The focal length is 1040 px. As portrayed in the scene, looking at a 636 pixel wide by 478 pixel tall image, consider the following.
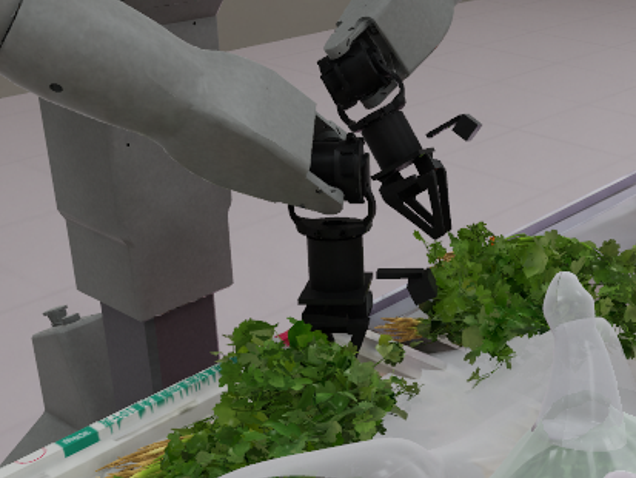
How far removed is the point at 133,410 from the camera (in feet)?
3.457

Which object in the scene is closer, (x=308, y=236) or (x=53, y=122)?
(x=308, y=236)

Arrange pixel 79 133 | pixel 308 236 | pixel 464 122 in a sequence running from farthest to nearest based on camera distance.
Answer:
pixel 79 133 > pixel 464 122 > pixel 308 236

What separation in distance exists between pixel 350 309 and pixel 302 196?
0.416 feet

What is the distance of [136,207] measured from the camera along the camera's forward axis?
56.05 inches

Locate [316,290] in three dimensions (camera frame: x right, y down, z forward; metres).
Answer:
(-0.001, 0.053, 1.080)

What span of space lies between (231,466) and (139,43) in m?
0.372

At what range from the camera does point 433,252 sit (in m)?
1.108

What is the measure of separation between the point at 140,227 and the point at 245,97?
493 millimetres

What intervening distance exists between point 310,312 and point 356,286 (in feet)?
0.177

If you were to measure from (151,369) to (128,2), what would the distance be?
52.2 centimetres

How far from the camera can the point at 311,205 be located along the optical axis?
1045 mm

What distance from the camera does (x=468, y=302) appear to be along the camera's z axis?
1059mm

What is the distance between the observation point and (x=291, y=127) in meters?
1.009

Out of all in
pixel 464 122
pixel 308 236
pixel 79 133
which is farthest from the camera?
pixel 79 133

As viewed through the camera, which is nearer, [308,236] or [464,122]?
[308,236]

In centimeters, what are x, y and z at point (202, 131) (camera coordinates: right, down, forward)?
(-10.0, -9.4, 97.6)

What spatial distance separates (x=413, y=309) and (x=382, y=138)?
21.7cm

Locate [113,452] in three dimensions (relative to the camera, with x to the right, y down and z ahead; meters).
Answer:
(-0.190, 0.202, 1.017)

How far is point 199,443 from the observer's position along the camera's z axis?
91.3 centimetres

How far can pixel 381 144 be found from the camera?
1256 millimetres

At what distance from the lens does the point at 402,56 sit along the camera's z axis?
1.284 m

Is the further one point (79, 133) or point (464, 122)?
point (79, 133)
